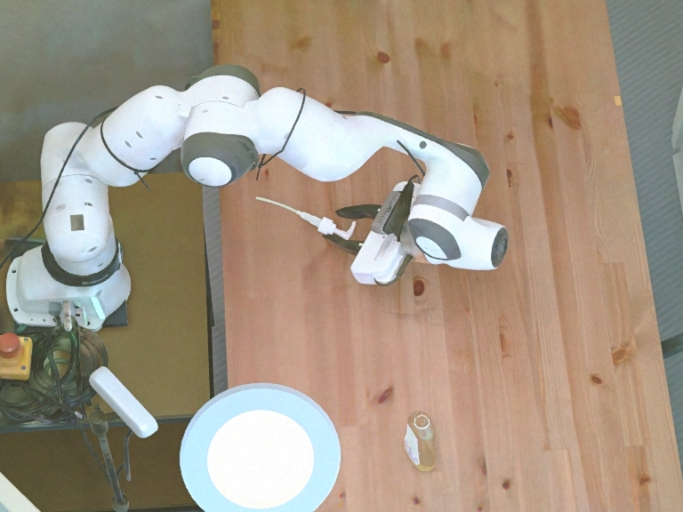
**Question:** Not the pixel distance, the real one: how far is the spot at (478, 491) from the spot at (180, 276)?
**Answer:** 0.73 metres

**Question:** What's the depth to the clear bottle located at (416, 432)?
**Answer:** 3.27 metres

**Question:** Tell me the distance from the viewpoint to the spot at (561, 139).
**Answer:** 3.68 metres

